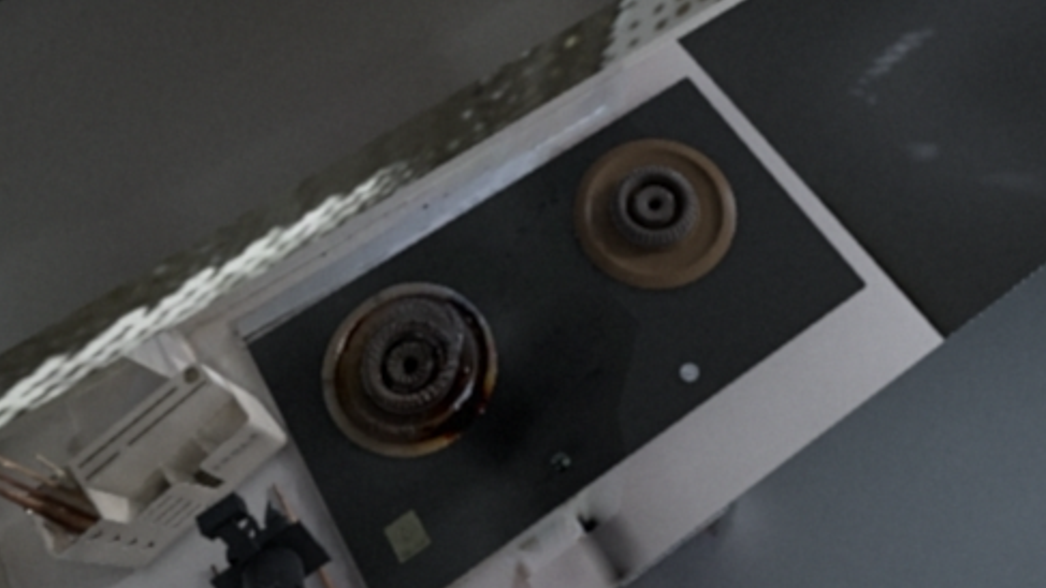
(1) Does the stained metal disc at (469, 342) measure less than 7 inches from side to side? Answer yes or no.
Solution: no
